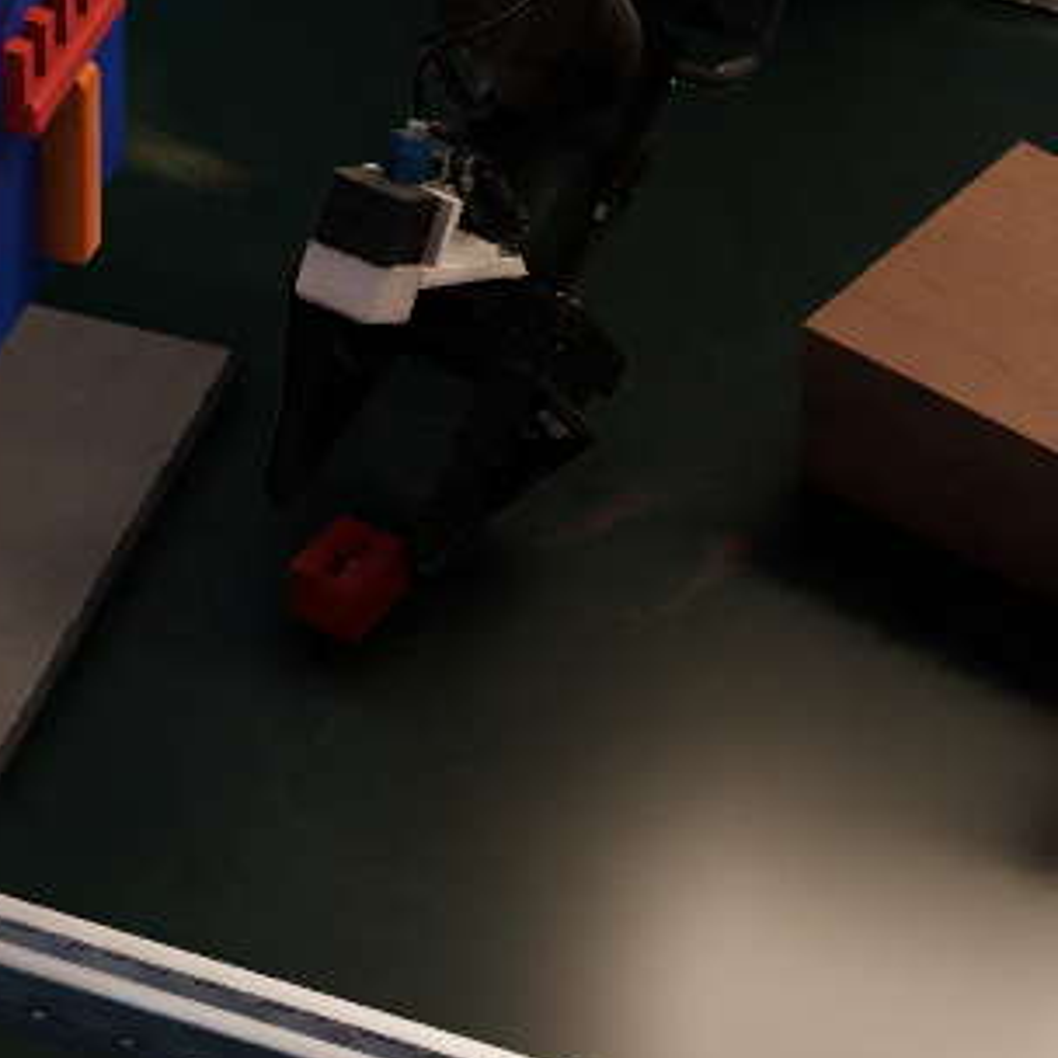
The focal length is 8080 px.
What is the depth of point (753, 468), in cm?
288.0
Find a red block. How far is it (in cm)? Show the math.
Position in the image: (335, 569)
Opposite edges: (306, 622), (393, 536)
Size in the image = √((393 - 306)² + (622 - 536)²) = 122 px
Physical size ≈ 4.3 cm
Distance = focal length · physical size / size in the image = 8080 · 4.3 / 122 = 284.8 cm
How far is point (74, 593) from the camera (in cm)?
282.6
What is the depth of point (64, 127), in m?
2.711
